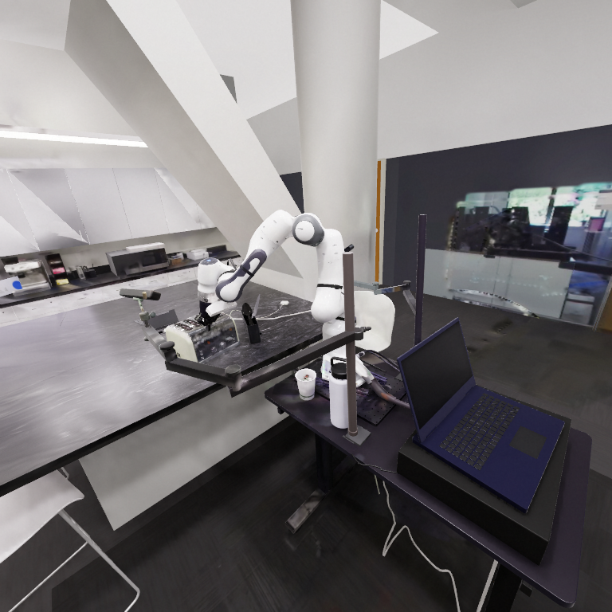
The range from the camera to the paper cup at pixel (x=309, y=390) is 1.21 metres.
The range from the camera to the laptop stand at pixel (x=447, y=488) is 0.77 metres.
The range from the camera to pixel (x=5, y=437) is 1.03 metres.
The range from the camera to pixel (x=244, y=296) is 2.29 metres.
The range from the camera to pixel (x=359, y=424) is 1.09 metres.
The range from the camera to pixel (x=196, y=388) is 1.22 metres.
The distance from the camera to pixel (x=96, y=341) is 1.71 metres.
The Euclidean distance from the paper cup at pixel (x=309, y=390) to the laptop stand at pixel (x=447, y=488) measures 0.58 metres.
